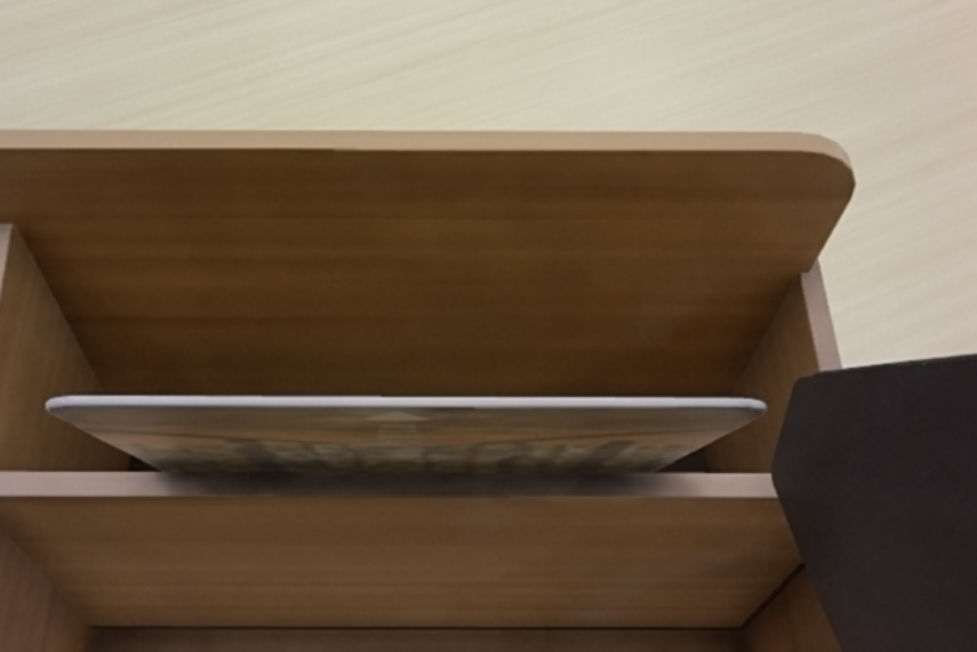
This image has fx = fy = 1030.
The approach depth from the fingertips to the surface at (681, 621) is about 2.3 centimeters.
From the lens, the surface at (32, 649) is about 12.2 centimeters away.
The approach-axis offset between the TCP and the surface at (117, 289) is 3.7 centimeters.
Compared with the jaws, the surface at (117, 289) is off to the left.
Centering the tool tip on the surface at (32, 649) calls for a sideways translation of 4.0 centimeters left.
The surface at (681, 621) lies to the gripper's right.
